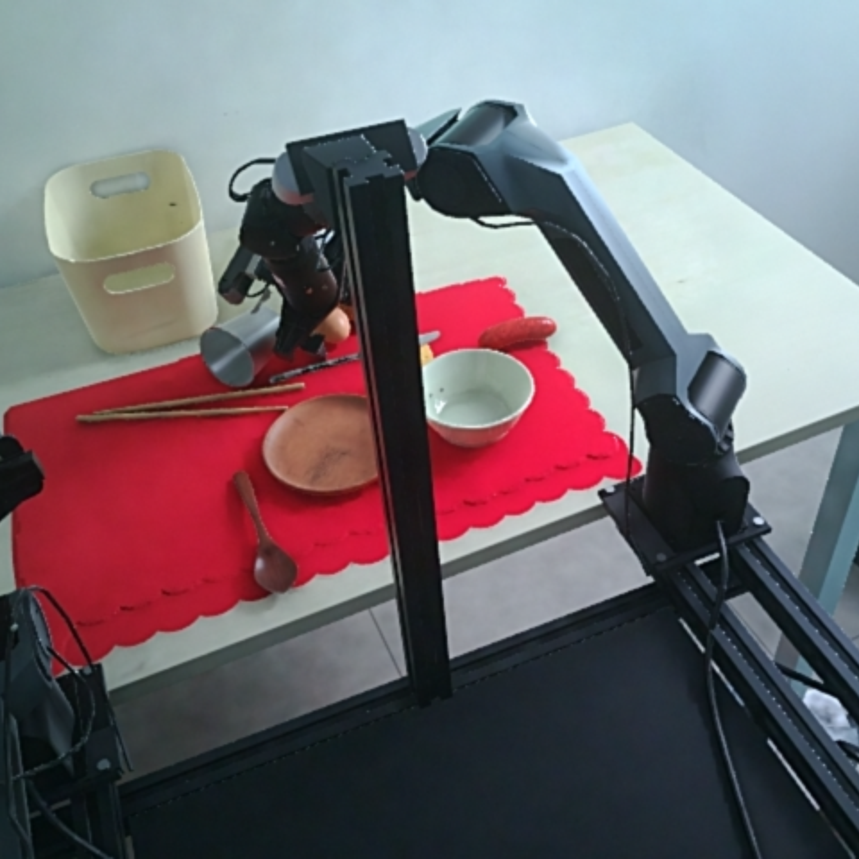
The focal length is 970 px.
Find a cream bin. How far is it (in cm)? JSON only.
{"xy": [156, 271], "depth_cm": 131.9}
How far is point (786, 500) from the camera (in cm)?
196.0
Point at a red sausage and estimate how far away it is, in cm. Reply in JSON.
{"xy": [532, 330], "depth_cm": 114.0}
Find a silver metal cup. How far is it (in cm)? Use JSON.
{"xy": [237, 357], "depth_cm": 115.3}
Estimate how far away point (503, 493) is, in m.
0.98
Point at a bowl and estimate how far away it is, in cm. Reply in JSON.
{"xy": [503, 389], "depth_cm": 107.1}
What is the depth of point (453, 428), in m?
0.99
